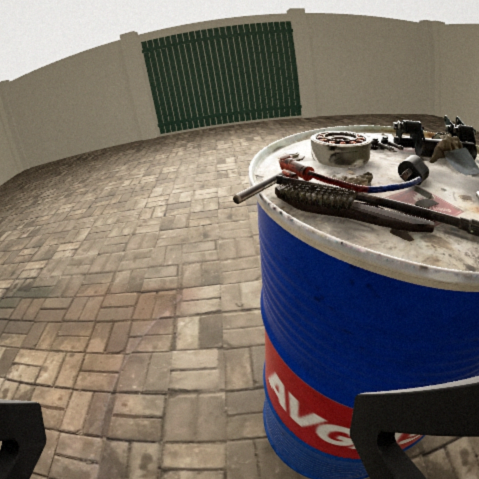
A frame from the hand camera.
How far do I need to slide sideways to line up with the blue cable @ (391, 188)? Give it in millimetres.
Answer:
right: 255 millimetres
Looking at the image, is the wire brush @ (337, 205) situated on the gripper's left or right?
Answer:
right
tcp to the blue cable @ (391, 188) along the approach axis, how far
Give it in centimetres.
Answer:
around 24.8 centimetres
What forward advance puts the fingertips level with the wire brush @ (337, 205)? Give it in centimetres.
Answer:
around 24.9 centimetres
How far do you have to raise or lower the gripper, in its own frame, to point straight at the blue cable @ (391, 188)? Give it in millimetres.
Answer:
up: 145 millimetres
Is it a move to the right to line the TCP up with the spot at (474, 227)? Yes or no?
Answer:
yes
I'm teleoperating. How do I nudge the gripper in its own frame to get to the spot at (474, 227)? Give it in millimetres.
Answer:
right: 318 millimetres / up: 80 millimetres / forward: 161 millimetres
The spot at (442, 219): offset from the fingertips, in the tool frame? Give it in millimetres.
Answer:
right: 288 millimetres / up: 94 millimetres / forward: 190 millimetres
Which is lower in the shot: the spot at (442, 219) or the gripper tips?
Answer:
the gripper tips
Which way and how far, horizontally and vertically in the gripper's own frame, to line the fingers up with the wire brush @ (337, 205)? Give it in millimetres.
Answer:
right: 167 millimetres / up: 120 millimetres
